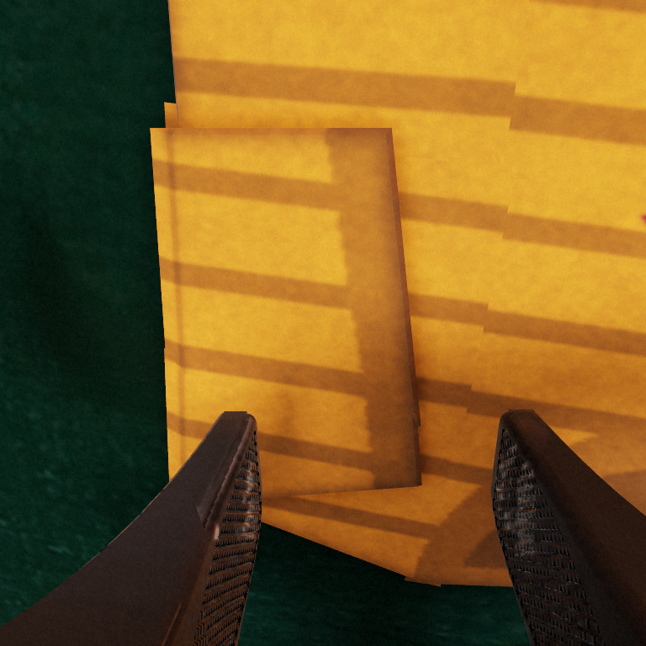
**vertical gripper-frame offset to point <426, 518>?**
Around 0.072 m down, I think.

**How far ahead along the tool axis is point <426, 518> from the TCP?**
Still 0.055 m.

**how far from point <480, 383> are the gripper tips right now**
Looks like 0.065 m.

